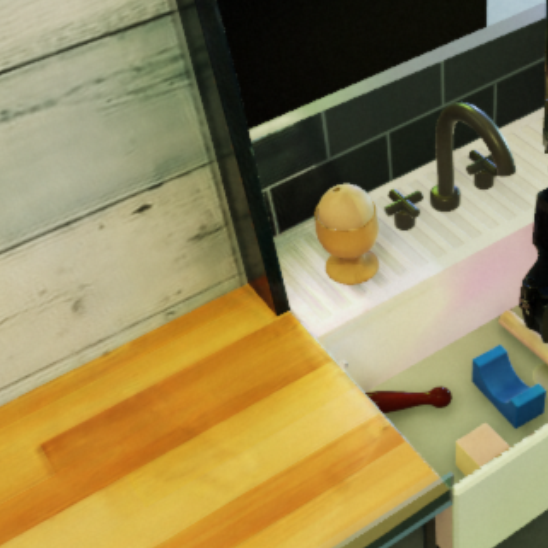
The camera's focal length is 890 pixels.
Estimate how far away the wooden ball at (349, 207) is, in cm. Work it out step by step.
Actual size: about 4.0 cm
Edge pixels: (319, 207), (373, 207)
Size in the image = 373 - 319 = 54 px
Depth = focal length * actual size / size in the image = 890 * 4.0 / 54 = 65.9 cm
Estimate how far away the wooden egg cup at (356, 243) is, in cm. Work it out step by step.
Actual size: about 3.9 cm
Edge pixels: (323, 245), (375, 242)
Size in the image = sqrt((375 - 323)^2 + (245 - 242)^2) = 52 px
Depth = focal length * actual size / size in the image = 890 * 3.9 / 52 = 66.8 cm
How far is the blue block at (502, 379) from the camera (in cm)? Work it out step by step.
Actual size: about 6.6 cm
Edge pixels: (480, 355), (536, 416)
Size in the image = sqrt((536 - 480)^2 + (416 - 355)^2) = 83 px
Depth = focal length * actual size / size in the image = 890 * 6.6 / 83 = 70.8 cm
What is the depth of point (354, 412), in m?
0.612
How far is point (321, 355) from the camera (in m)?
0.648
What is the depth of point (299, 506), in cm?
56.4
